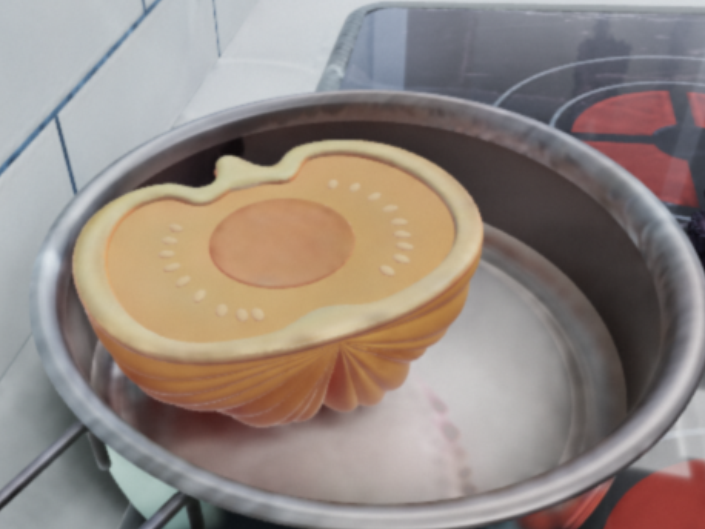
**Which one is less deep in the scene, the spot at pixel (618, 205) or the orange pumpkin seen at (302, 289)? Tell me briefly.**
It looks like the orange pumpkin seen at (302, 289) is nearer.

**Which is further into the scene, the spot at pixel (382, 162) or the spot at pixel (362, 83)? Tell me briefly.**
It would be the spot at pixel (362, 83).

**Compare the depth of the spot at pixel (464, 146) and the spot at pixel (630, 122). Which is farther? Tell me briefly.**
I'd go with the spot at pixel (630, 122).

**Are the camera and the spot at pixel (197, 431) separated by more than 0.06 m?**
Yes

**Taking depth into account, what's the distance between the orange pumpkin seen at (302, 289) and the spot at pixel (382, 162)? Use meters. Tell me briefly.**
That's roughly 0.035 m.

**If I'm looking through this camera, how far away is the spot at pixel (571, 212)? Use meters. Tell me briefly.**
0.141 m, roughly.

